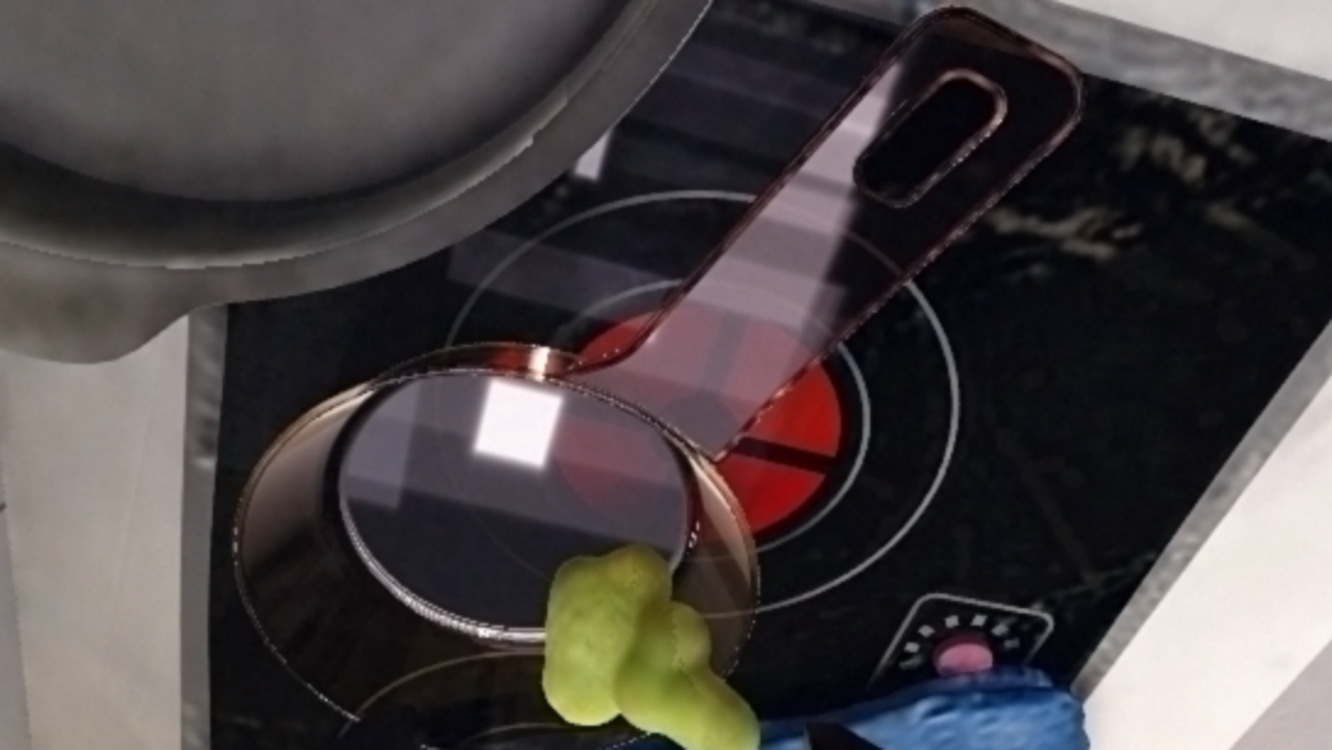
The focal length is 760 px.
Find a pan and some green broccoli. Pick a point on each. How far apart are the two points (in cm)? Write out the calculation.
Pan: at (345, 580), depth ≈ 14.9 cm
Green broccoli: at (602, 631), depth ≈ 13.1 cm
Difference in the image plane ≈ 5.1 cm
Depth difference = 14.9 - 13.1 = 1.8 cm
Straight-line distance = √(difference in the image plane² + depth difference²) = √(5.1² + 1.8²) = 5.4 cm
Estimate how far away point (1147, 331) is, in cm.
12.8
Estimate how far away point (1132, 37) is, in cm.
10.8
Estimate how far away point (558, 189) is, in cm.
12.0
